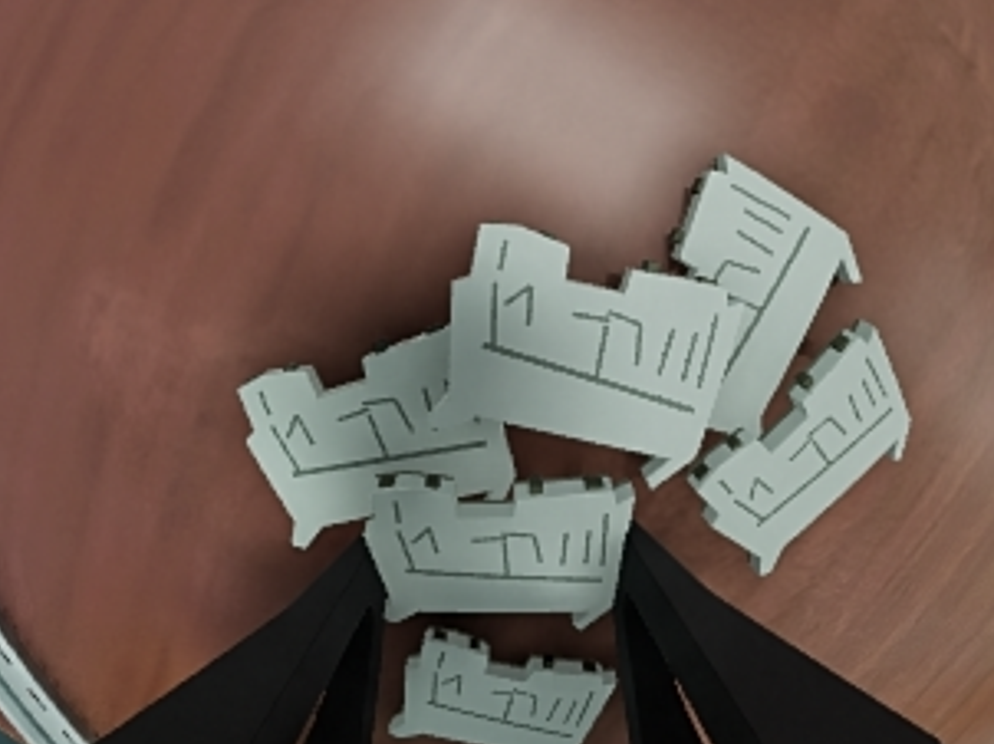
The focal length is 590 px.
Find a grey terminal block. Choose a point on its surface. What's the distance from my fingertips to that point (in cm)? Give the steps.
Where the fingertips would meet: at (497, 547), depth ≈ 11.6 cm
Grey terminal block: at (564, 528), depth ≈ 10.2 cm
Forward = object depth − fingertip depth = 10.2 − 11.6 = -1.4 cm
Right of the fingertips ≈ 1.2 cm
Down from the fingertips ≈ -0.6 cm
Total distance = √(forward² + right² + down²) = √((-1.4)² + 1.2² + (-0.6)²) = 1.9 cm
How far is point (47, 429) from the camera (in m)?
0.11
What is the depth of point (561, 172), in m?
0.10
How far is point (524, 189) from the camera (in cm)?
9.8
